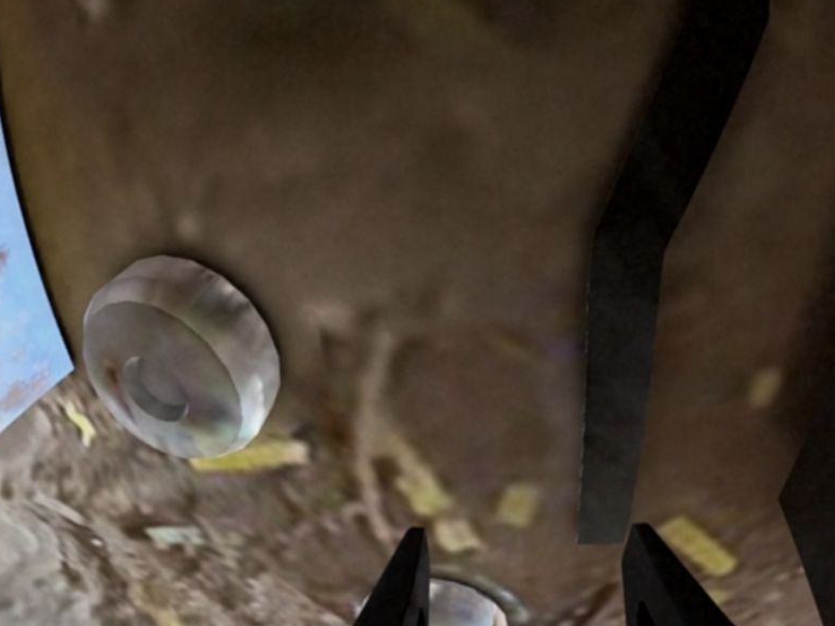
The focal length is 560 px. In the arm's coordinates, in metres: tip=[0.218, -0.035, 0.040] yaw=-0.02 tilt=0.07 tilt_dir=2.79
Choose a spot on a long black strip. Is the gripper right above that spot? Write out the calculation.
Long black strip: at (676, 121)
Going straight down, the gripper lands at: (531, 317)
Offset right in the picture ≈ 0.036 m
Offset up in the picture ≈ 0.068 m
Picture right, in the arm's axes = (cos(yaw), sin(yaw)) = (cos(-0.02), sin(-0.02)) = (1.000, -0.020)
Picture up, in the arm's axes = (-sin(yaw), cos(yaw)) = (0.020, 1.000)
Move = offset right × picture right + offset up × picture up = 0.036 × (1.000, -0.020) + 0.068 × (0.020, 1.000) = (0.037, 0.067) m
Goal = tip + move = (0.218, -0.035) + (0.037, 0.067) = (0.255, 0.032) m
Distance to move = √(0.037² + 0.067²) = 0.077 m
Lined up (within 0.02 m)? 0.077 ≥ 0.02, so no
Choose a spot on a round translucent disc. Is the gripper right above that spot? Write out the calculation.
Round translucent disc: at (189, 366)
Going straight down, the gripper lands at: (531, 317)
Offset right in the picture ≈ -0.107 m
Offset up in the picture ≈ -0.003 m
Picture right, in the arm's axes = (cos(yaw), sin(yaw)) = (cos(-0.02), sin(-0.02)) = (1.000, -0.020)
Picture up, in the arm's axes = (-sin(yaw), cos(yaw)) = (0.020, 1.000)
Move = offset right × picture right + offset up × picture up = -0.107 × (1.000, -0.020) + (-0.003) × (0.020, 1.000) = (-0.107, -0.001) m
Goal = tip + move = (0.218, -0.035) + (-0.107, -0.001) = (0.111, -0.036) m
Distance to move = √((-0.107)² + (-0.001)²) = 0.107 m
Lined up (within 0.02 m)? 0.107 ≥ 0.02, so no
